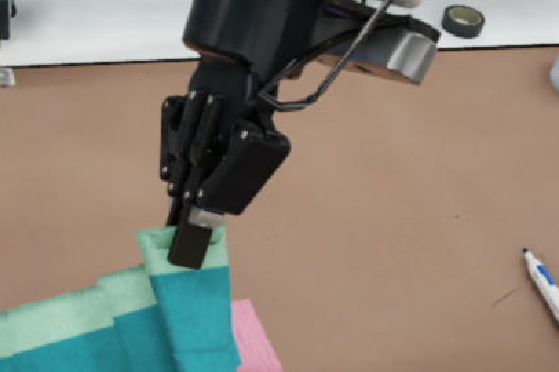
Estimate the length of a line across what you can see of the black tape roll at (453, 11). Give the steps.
Physical size ~ 5.5 cm
Edges: (442, 15), (483, 28)
Size in the image = sqrt((483 - 442)**2 + (28 - 15)**2) = 43 px
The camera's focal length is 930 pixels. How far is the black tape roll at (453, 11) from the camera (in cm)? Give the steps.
Distance from the camera = focal length * physical size / size in the image = 930 * 5.5 / 43 = 119.0 cm
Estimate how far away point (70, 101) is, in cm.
103.2
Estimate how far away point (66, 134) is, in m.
0.991
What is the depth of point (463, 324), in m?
0.872
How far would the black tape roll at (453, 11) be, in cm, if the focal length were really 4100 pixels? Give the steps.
Distance from the camera = focal length * physical size / size in the image = 4100 * 5.5 / 43 = 524.4 cm
